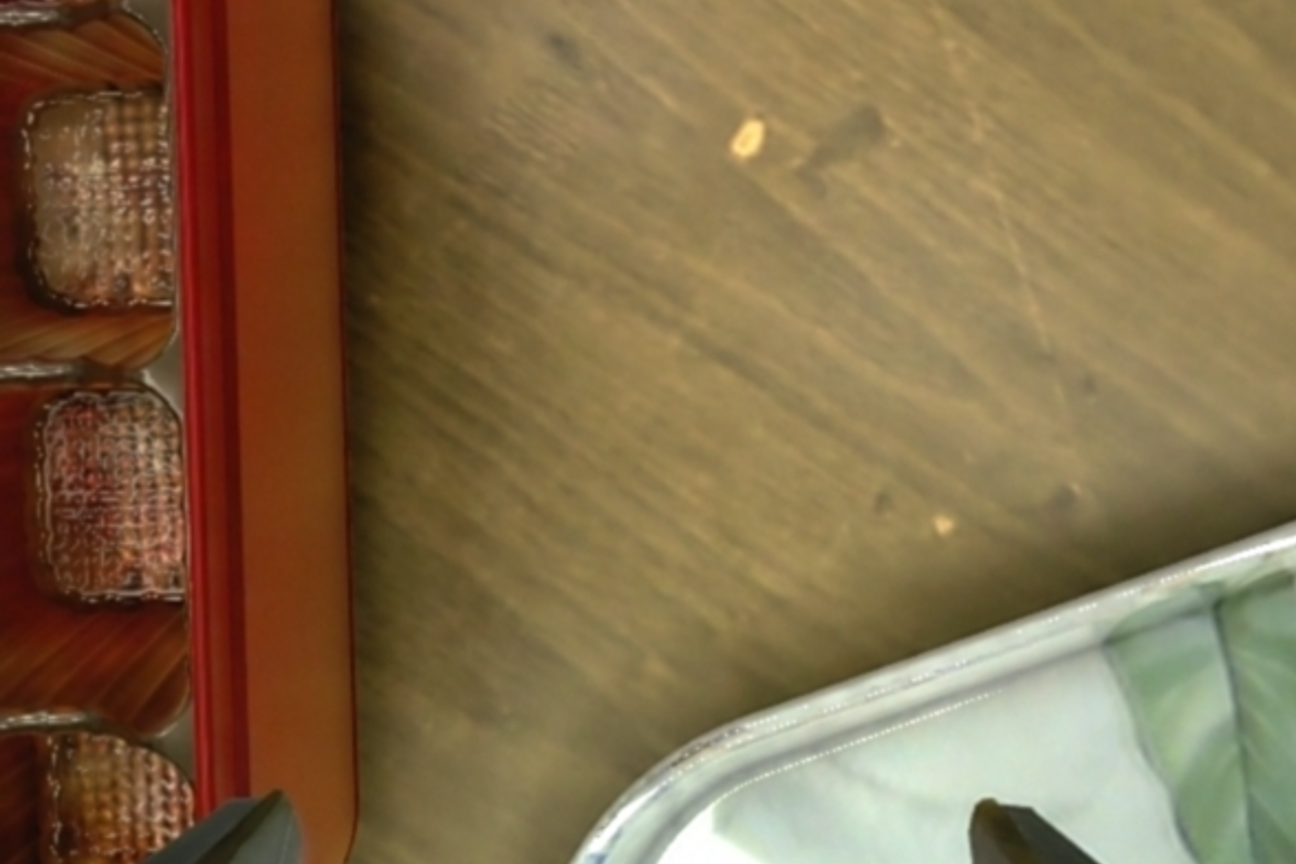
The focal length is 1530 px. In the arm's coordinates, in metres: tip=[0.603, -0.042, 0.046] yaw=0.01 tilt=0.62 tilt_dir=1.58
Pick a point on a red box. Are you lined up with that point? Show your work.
Red box: pixel (278, 673)
Spot straight below the gripper: (666, 507)
Offset right in the image ≈ -0.047 m
Offset up in the image ≈ -0.014 m
Image right, in the arm's axes = (cos(yaw), sin(yaw)) = (cos(0.01), sin(0.01)) = (1.000, 0.010)
Image up, in the arm's axes = (-sin(yaw), cos(yaw)) = (-0.010, 1.000)
Move = offset right × image right + offset up × image up = -0.047 × (1.000, 0.010) + (-0.014) × (-0.010, 1.000) = (-0.047, -0.014) m
Goal = tip + move = (0.603, -0.042) + (-0.047, -0.014) = (0.556, -0.056) m
Distance to move = √((-0.047)² + (-0.014)²) = 0.049 m
Lined up (within 0.02 m)? 0.049 ≥ 0.02, so no
